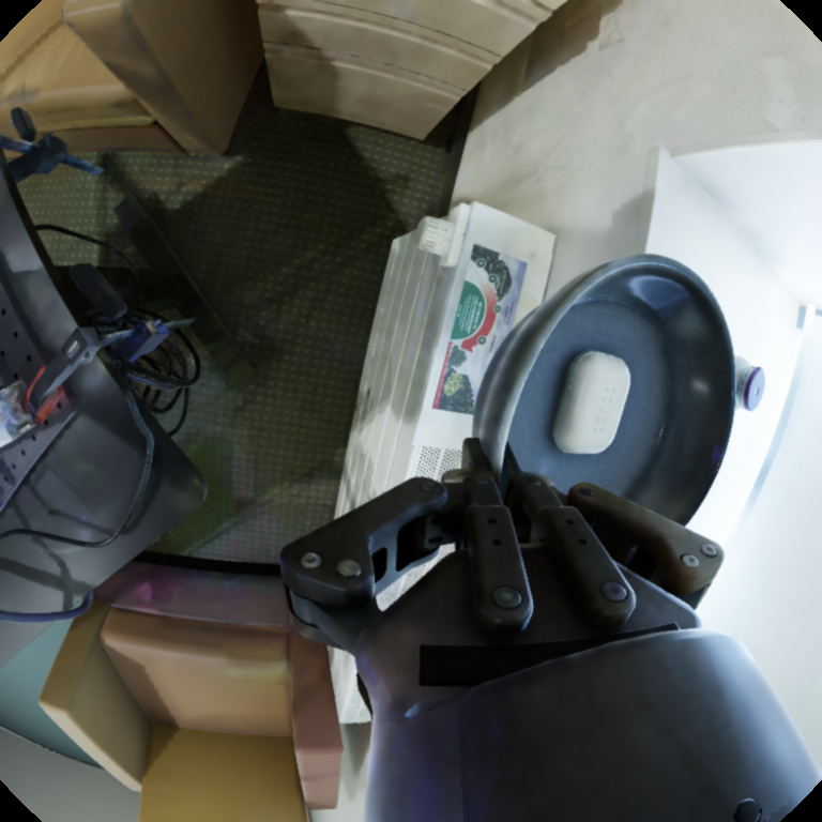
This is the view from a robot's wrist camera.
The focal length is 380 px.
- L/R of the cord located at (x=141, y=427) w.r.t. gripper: left
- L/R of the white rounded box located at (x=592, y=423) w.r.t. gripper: right
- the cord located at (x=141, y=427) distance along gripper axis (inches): 3
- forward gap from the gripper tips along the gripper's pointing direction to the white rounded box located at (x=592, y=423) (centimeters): 3
